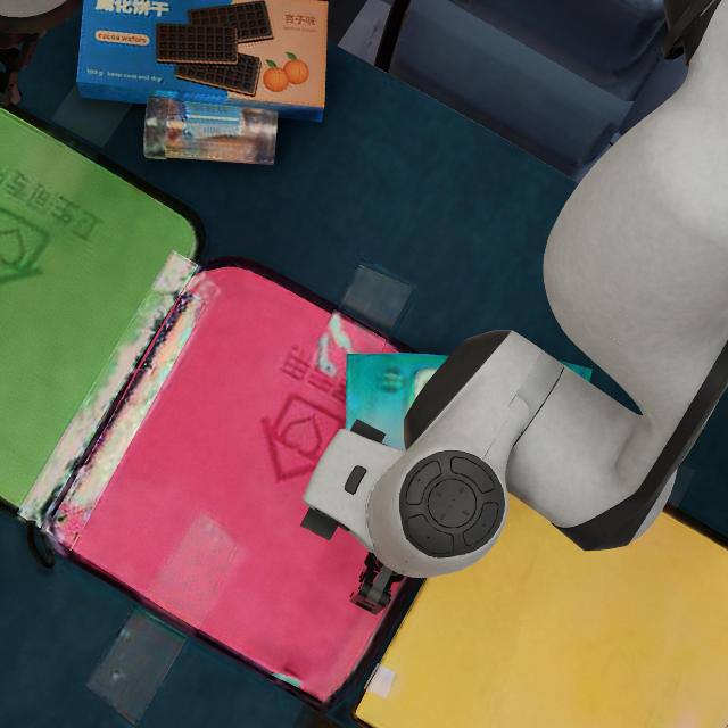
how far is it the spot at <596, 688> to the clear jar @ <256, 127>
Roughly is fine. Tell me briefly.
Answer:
About 2 ft apart.
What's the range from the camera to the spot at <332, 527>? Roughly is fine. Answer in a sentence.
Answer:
That's 4 ft.
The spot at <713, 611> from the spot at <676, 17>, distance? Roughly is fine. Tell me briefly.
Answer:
2 ft
